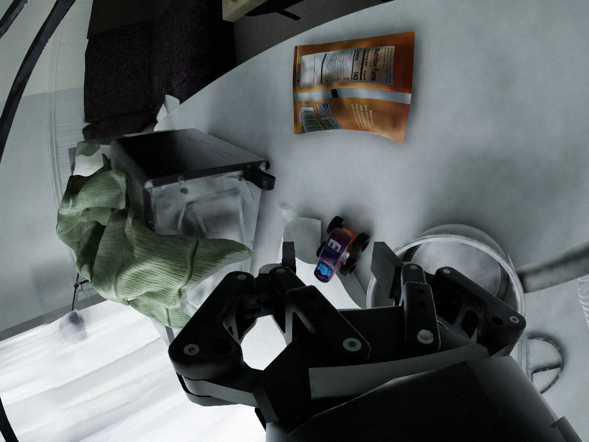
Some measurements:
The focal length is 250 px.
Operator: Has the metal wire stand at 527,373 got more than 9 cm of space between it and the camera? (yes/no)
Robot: Yes.
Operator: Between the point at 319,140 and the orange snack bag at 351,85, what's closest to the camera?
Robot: The orange snack bag at 351,85.
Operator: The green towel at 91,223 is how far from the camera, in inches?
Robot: 11.7 in.
